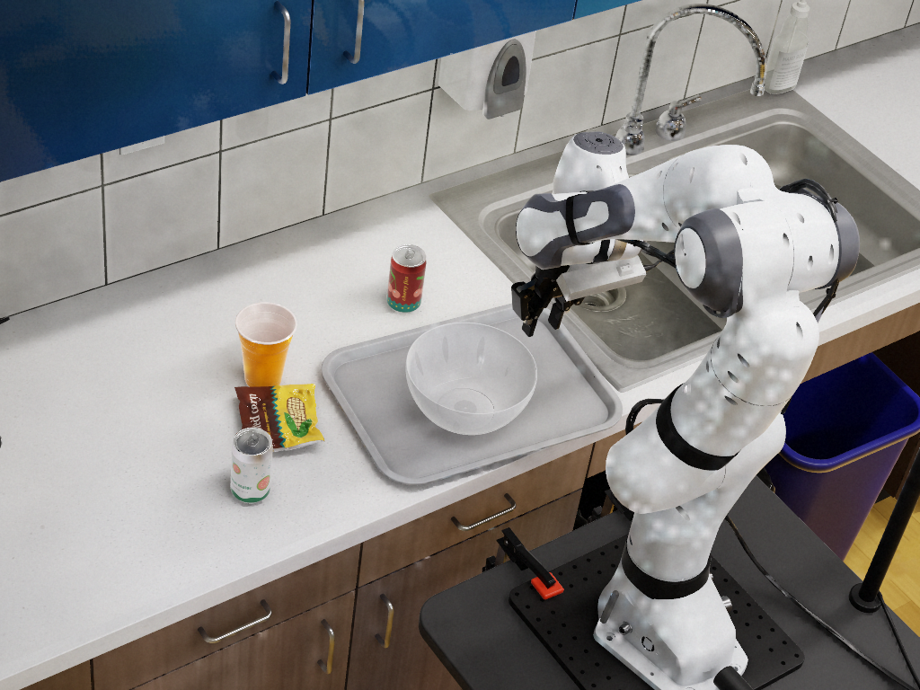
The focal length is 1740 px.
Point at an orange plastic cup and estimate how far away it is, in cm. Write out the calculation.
Pixel: (260, 321)
Endpoints: (266, 301), (266, 386)
Apparent span = 386 − 301 = 85 px
True span ≈ 12.8 cm
Distance = focal length × true span / apparent span = 1740 × 12.8 / 85 = 262.0 cm
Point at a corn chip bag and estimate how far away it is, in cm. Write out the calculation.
Pixel: (283, 403)
Endpoints: (241, 422), (316, 409)
Apparent span = √((316 − 241)² + (422 − 409)²) = 76 px
True span ≈ 11.5 cm
Distance = focal length × true span / apparent span = 1740 × 11.5 / 76 = 263.3 cm
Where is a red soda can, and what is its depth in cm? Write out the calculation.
Pixel: (414, 266)
Endpoints: (402, 313), (410, 244)
Apparent span = √((410 − 402)² + (313 − 244)²) = 69 px
True span ≈ 11.3 cm
Distance = focal length × true span / apparent span = 1740 × 11.3 / 69 = 285.0 cm
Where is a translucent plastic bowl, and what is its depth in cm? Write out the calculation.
Pixel: (488, 379)
Endpoints: (407, 378), (537, 378)
Apparent span = 537 − 407 = 130 px
True span ≈ 20.4 cm
Distance = focal length × true span / apparent span = 1740 × 20.4 / 130 = 273.0 cm
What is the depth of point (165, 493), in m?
2.474
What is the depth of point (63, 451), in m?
2.511
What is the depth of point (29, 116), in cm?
201.0
